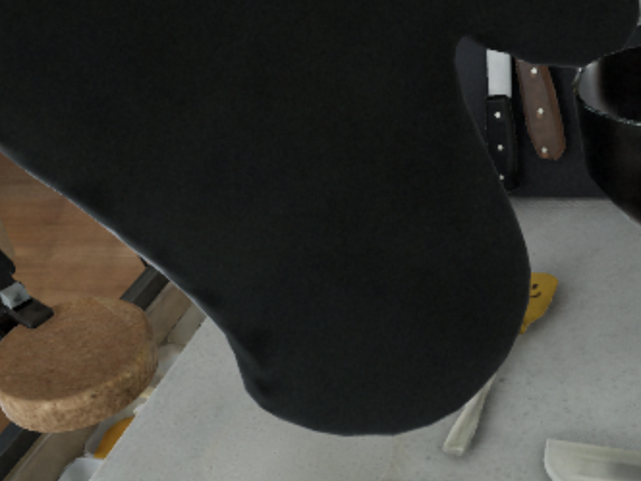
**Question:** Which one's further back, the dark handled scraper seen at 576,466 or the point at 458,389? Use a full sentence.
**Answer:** Comparing how far the dark handled scraper seen at 576,466 and the point at 458,389 are from the camera, the farther is the dark handled scraper seen at 576,466.

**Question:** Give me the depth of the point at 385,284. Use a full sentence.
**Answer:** The camera is separated from the point at 385,284 by 0.258 m.

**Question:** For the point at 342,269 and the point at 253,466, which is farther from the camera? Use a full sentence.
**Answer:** Of the point at 342,269 and the point at 253,466, the more remote from the camera is the point at 253,466.

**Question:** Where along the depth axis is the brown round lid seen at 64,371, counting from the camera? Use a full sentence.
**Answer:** The depth of the brown round lid seen at 64,371 is 0.631 m.

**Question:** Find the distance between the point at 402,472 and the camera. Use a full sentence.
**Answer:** The image puts the point at 402,472 at a depth of 0.683 m.

